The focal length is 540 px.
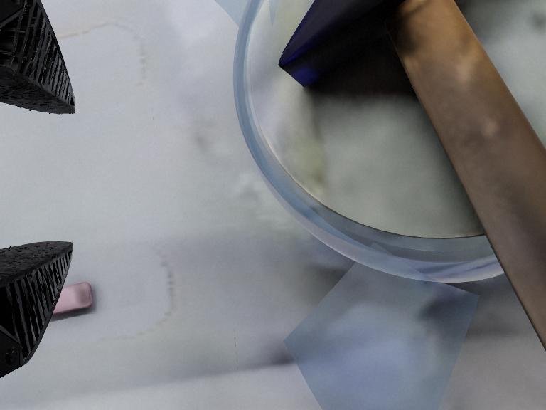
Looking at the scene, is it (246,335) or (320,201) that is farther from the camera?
(246,335)

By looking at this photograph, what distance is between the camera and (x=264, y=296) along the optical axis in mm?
233

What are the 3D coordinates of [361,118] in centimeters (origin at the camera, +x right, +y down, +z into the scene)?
(2.9, -2.8, 17.7)

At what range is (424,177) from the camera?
6.74 inches

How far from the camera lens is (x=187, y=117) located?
0.813 ft

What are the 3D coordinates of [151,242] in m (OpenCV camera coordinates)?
(-0.056, 0.017, 0.249)

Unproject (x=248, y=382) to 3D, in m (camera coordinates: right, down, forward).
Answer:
(-0.011, 0.076, 0.233)

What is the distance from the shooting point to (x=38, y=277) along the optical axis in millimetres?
159

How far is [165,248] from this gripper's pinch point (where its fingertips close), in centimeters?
6.5

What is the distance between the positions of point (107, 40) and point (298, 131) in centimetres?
13.0

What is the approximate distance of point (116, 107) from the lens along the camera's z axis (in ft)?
0.85

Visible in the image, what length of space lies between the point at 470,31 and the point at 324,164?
2.32 inches

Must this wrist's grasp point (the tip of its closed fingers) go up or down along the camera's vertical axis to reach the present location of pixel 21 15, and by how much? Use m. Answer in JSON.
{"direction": "up", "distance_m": 0.040}

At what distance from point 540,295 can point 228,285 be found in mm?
131

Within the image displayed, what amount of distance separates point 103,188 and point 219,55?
8.3cm

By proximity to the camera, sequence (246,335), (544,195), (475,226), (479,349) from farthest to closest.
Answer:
(246,335), (479,349), (475,226), (544,195)

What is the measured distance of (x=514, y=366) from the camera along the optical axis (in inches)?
8.12

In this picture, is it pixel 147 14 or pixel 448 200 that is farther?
pixel 147 14

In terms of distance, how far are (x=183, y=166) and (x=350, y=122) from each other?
96mm

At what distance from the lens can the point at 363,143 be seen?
177 mm

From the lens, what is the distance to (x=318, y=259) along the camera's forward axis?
22.8cm

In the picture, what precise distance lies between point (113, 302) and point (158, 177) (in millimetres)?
62

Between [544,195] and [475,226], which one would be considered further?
[475,226]

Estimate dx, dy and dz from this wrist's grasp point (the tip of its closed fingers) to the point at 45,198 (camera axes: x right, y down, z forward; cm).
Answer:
(-3.6, 0.7, 6.9)

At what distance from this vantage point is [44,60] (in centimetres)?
15.6

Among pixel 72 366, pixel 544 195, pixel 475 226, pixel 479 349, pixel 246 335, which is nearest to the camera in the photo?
pixel 544 195

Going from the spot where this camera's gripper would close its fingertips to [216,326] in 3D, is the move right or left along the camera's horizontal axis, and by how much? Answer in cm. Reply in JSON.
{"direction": "right", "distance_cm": 5.0}
